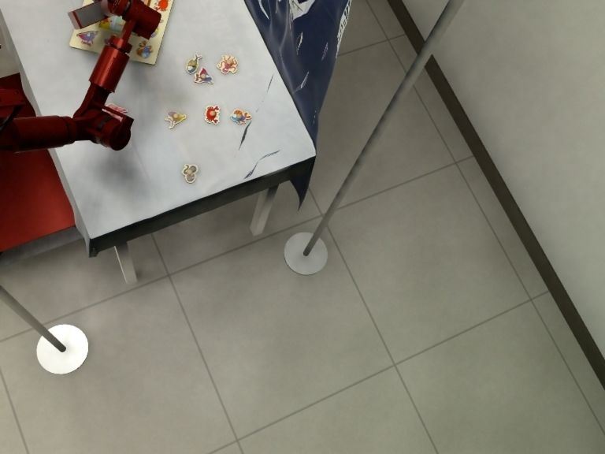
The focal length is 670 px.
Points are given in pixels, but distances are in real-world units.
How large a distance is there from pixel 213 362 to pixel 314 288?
439 mm

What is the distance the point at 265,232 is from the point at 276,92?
2.479ft

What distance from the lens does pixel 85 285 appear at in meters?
2.25

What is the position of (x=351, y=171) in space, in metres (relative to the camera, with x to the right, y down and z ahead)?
(0.126, -0.142, 1.713)

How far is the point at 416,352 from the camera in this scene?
237.1 cm

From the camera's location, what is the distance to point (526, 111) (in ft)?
7.54

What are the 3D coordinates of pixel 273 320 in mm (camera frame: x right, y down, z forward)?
(-100, 325, 2323)

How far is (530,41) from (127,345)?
1651mm

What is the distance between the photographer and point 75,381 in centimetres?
215.0

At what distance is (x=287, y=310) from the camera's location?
2342 mm

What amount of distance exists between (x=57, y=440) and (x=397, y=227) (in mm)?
1375

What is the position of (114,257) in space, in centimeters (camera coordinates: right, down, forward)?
(-64.8, 10.5, 230.2)

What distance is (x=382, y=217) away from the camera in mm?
2519

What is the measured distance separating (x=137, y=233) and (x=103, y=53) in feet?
1.48

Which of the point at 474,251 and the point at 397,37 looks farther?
the point at 397,37

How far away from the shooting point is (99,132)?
142.8 cm

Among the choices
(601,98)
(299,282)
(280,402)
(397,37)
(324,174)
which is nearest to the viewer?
(601,98)

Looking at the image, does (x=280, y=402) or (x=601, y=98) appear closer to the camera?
(x=601, y=98)

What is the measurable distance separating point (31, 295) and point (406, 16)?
5.919 ft

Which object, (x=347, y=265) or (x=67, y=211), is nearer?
(x=67, y=211)

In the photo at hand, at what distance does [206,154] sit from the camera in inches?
66.11

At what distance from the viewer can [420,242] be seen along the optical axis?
2512 millimetres

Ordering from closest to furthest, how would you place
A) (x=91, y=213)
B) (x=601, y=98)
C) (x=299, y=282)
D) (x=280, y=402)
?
(x=91, y=213) → (x=601, y=98) → (x=280, y=402) → (x=299, y=282)
